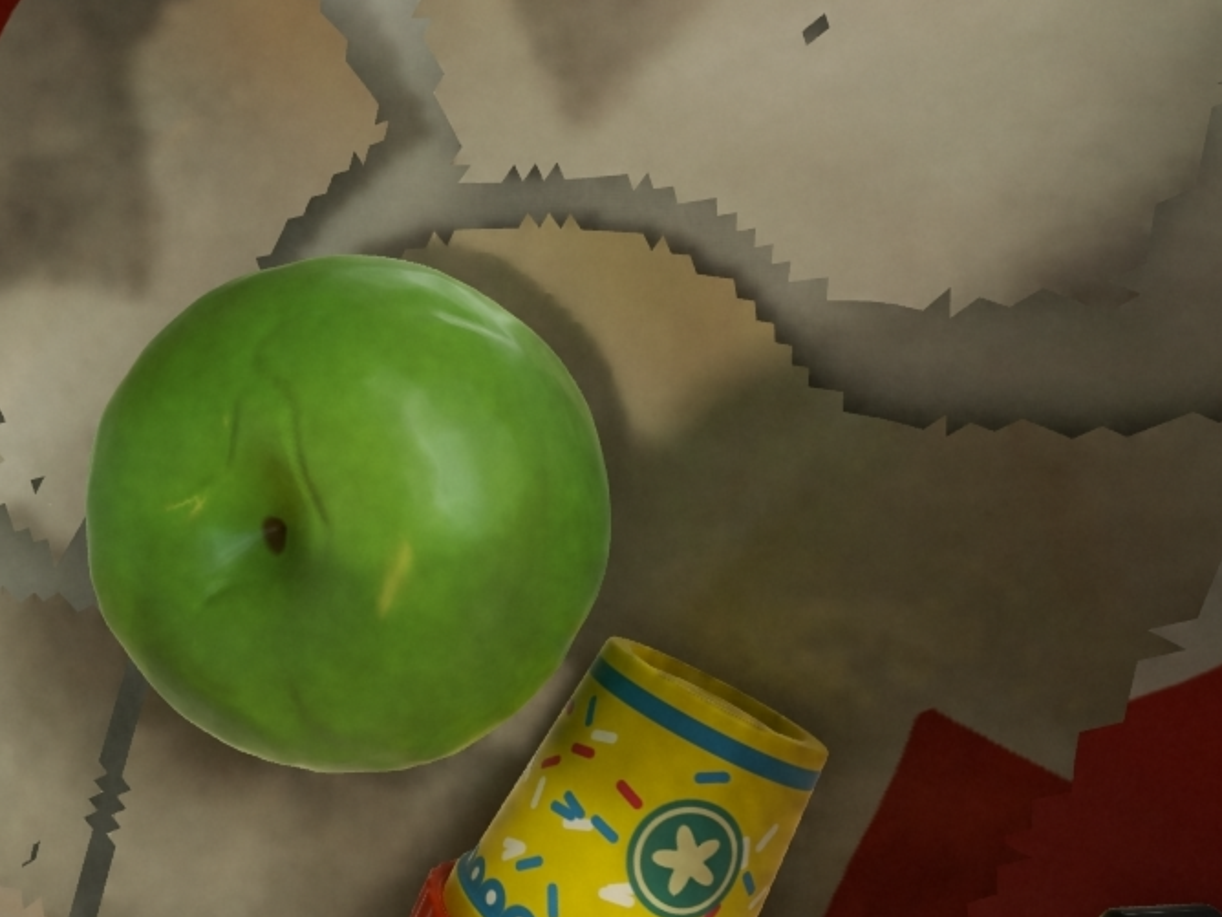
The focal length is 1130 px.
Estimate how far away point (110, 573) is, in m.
0.16
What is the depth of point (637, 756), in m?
0.16
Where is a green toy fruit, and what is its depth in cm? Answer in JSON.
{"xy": [447, 542], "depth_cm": 13.9}
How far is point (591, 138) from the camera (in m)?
0.17
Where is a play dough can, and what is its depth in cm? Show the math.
Location: (655, 811)
Opposite edges: (514, 786), (760, 909)
Size in pixels = sqrt((760 - 514)**2 + (909 - 786)**2) = 275 px
Actual size ~ 4.0 cm
Depth = focal length * actual size / size in pixels = 1130 * 4.0 / 275 = 16.4 cm
